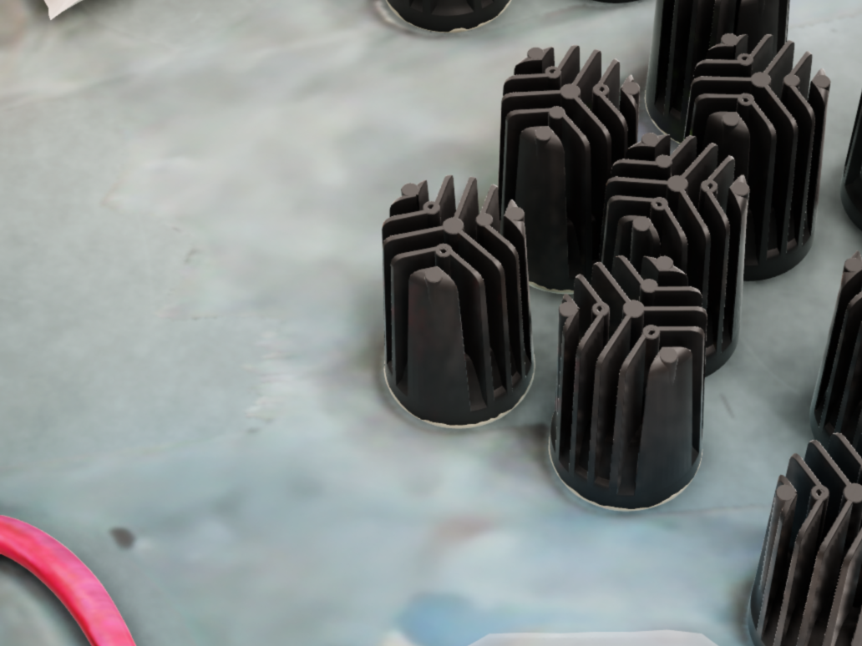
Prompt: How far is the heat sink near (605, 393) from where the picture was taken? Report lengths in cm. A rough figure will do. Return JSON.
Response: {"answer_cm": 70}

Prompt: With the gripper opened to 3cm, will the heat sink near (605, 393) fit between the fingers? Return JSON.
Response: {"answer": false}

